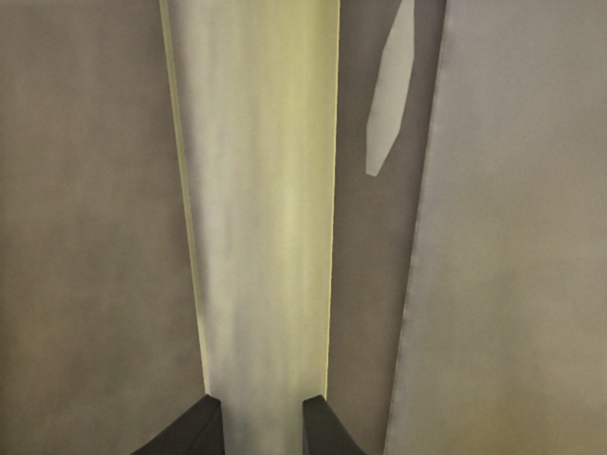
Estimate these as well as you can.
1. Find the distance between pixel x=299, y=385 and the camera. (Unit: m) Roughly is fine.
0.10 metres
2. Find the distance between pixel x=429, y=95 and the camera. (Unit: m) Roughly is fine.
0.12 metres
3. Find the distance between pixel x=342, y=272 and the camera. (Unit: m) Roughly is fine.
0.14 metres
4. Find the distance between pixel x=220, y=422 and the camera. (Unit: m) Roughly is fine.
0.11 metres
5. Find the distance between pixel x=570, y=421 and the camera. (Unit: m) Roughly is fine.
0.15 metres
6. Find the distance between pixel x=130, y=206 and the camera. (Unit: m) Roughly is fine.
0.13 metres
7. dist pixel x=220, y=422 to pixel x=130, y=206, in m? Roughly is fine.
0.06 metres
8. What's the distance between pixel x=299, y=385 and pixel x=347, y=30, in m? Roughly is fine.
0.07 metres
